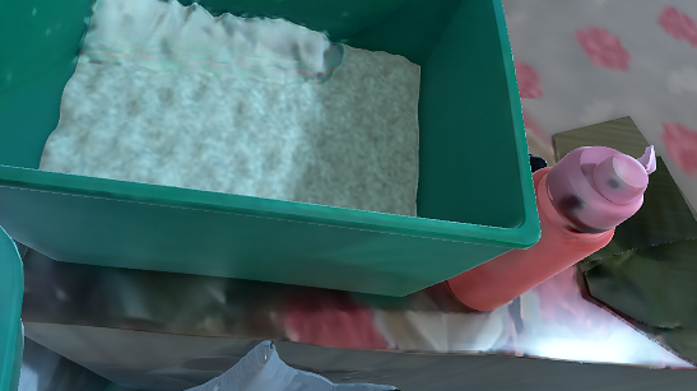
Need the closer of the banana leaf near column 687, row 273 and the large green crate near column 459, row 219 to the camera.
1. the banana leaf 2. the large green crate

2

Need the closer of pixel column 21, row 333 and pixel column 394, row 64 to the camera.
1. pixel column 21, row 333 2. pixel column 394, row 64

1

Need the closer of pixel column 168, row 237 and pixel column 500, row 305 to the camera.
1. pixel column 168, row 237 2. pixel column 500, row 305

1

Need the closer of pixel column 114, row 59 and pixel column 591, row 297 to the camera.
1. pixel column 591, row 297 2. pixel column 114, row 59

2

